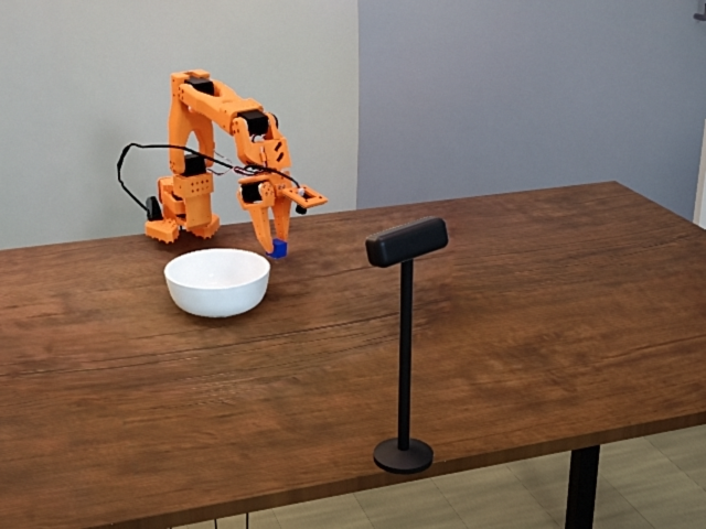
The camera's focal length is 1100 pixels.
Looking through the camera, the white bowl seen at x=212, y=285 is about 1.48 m away.
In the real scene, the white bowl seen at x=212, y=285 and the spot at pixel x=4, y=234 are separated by 0.84 m, point to point.
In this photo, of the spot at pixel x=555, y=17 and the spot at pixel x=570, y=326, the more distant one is the spot at pixel x=555, y=17.
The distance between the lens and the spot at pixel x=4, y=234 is 2.16 m.
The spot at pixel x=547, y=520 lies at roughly 2.27 m from the camera.
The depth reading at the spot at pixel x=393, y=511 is 2.30 m.
